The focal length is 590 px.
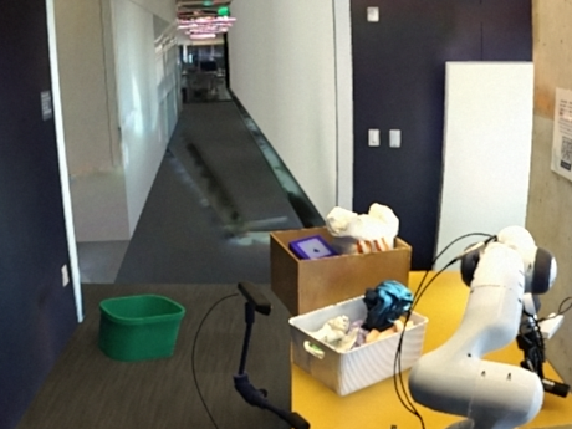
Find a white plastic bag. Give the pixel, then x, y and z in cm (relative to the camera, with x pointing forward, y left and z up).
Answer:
(374, 229), at (232.2, -35.1, -5.8)

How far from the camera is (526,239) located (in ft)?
4.228

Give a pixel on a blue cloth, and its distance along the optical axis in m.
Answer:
(379, 313), 1.930 m

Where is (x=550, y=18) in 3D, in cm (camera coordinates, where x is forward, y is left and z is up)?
(182.8, -92.2, 66.0)

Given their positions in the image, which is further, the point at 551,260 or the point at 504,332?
the point at 551,260

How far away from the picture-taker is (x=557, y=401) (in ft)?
5.512

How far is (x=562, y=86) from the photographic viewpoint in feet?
5.893

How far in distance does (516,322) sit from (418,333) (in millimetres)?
856

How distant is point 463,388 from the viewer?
0.990 m

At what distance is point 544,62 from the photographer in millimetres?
1922

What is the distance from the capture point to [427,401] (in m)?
1.024

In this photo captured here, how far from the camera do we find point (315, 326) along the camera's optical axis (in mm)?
2005

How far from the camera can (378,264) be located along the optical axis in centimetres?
226.6

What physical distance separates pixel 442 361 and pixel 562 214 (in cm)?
107.4

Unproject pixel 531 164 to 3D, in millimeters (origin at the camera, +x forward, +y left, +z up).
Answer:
(2100, -927, 184)

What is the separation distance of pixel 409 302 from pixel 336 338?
0.913ft

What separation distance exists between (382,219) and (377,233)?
12.5 centimetres
